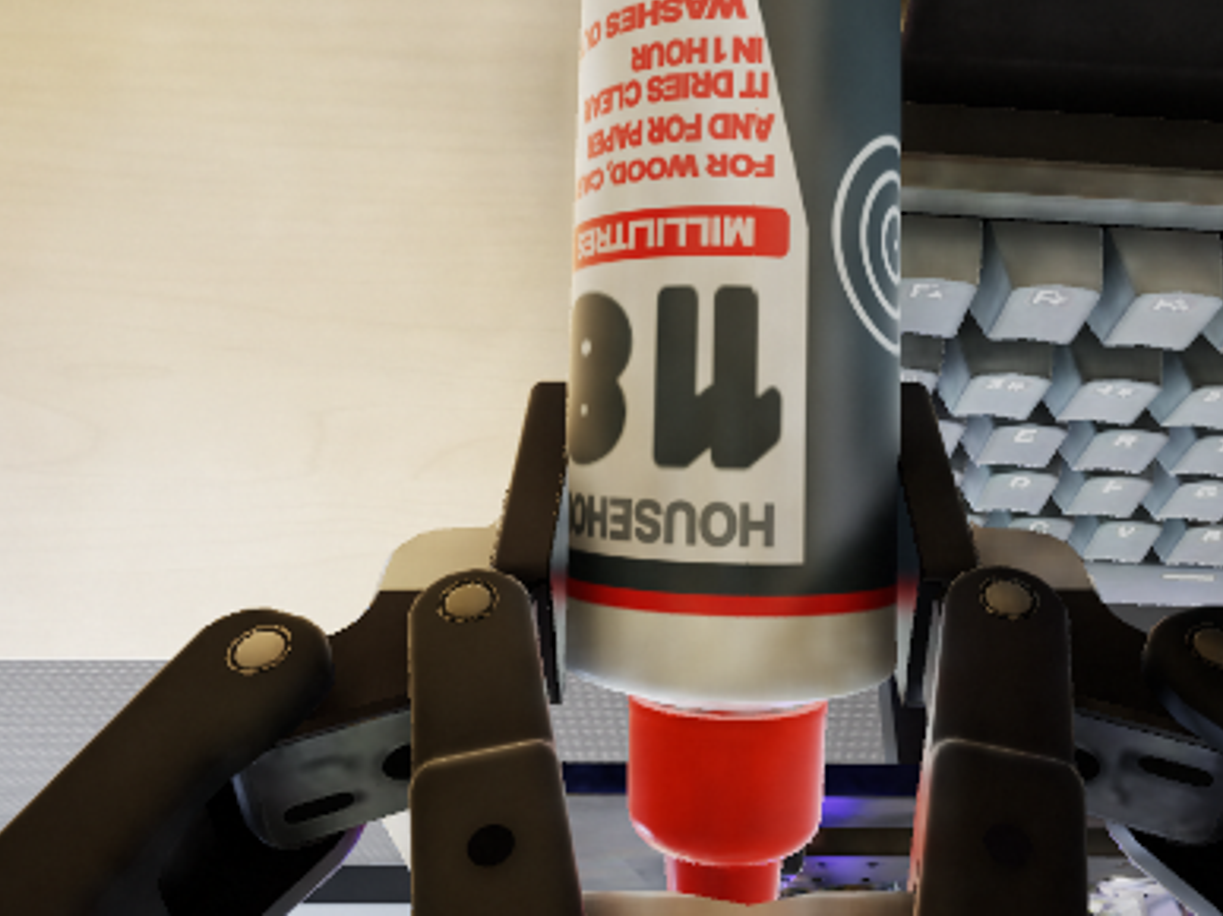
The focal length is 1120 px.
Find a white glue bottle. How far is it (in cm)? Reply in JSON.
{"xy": [750, 33], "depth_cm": 12.5}
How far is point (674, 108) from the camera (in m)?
0.125
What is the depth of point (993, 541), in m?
0.125
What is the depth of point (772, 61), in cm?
12.5
